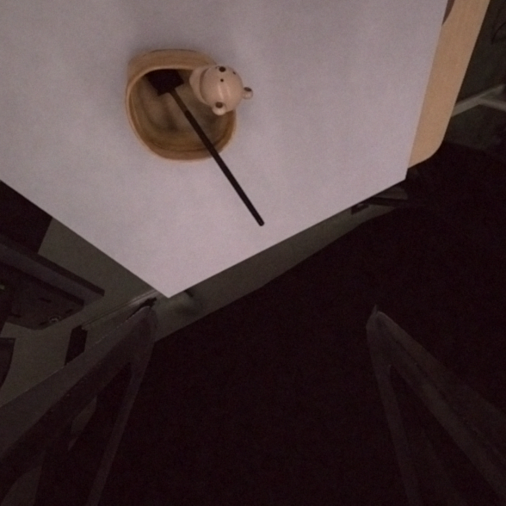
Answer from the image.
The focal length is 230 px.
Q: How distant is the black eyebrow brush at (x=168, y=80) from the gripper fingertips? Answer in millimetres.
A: Approx. 203mm
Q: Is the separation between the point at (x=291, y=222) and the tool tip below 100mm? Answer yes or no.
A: No
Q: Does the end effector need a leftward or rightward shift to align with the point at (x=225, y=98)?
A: Left
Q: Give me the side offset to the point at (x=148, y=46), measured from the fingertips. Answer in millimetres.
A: 102mm to the left
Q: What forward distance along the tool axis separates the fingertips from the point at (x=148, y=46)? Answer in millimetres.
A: Approx. 180mm
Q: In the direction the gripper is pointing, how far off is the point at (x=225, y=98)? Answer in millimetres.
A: Approx. 104mm
